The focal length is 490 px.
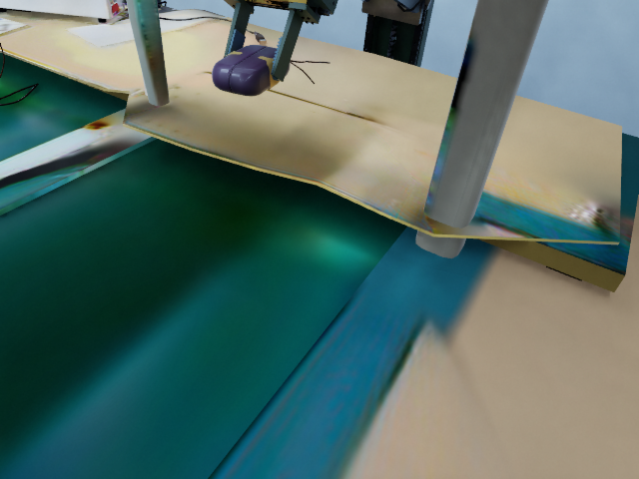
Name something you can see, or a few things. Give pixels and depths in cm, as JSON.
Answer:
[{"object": "purple plastic gadget", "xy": [252, 76], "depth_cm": 56.7}, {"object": "white sheet", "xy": [112, 29], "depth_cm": 95.9}]

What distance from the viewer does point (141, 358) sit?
0.44 metres

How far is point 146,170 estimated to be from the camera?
0.69 metres

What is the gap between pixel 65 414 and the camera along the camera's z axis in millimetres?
397

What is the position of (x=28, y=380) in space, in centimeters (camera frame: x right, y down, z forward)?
(-24.9, 12.1, 41.8)

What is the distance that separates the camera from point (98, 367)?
0.43 m

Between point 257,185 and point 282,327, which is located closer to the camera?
point 282,327

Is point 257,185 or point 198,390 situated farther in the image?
point 257,185

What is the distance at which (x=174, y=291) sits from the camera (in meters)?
0.51

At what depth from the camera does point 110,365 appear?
43.5 cm

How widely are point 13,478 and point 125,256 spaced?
0.803 ft

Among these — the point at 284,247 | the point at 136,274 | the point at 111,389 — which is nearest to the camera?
the point at 111,389

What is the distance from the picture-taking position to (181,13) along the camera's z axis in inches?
42.36

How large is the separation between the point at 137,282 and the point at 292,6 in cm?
36.2

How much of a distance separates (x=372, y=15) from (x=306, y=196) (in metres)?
0.67

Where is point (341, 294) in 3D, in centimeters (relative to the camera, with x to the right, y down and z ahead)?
(2.4, 6.0, 52.6)

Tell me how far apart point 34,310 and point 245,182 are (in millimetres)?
307

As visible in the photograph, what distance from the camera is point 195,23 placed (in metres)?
1.03
